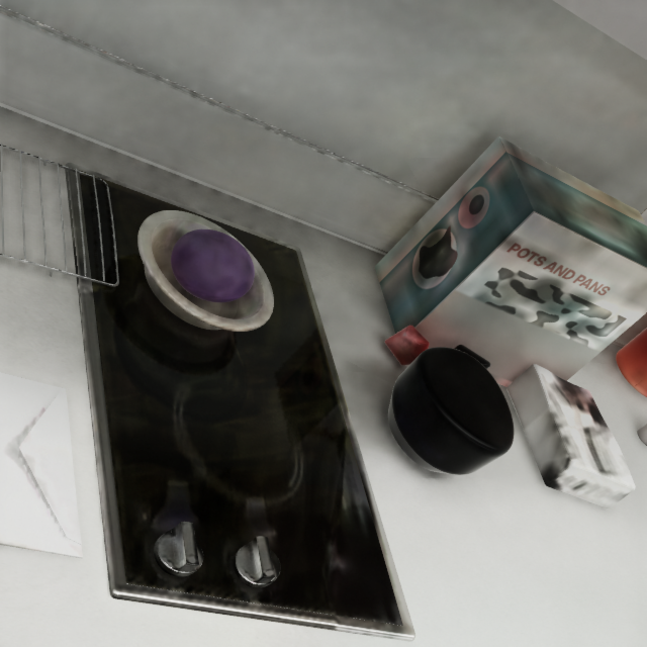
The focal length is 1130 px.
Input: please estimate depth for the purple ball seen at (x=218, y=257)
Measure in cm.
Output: Relative to the camera, the purple ball seen at (x=218, y=257) sits at a depth of 112.3 centimetres.
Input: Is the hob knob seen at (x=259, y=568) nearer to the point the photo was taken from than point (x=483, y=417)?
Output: yep
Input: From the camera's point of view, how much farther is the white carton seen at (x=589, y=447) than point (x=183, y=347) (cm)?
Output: The depth gap between point (x=183, y=347) and the farther white carton seen at (x=589, y=447) is 27.4 centimetres.
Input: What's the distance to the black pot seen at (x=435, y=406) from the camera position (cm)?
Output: From the lens, the black pot seen at (x=435, y=406) is about 116.6 centimetres away.
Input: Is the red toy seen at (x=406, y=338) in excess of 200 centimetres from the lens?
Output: nope
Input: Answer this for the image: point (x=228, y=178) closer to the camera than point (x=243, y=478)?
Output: nope
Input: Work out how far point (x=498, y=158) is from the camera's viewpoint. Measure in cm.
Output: In this image, the depth of point (x=498, y=158) is roughly 130.8 centimetres.
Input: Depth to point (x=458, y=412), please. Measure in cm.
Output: The camera is separated from point (x=458, y=412) by 117.6 centimetres.
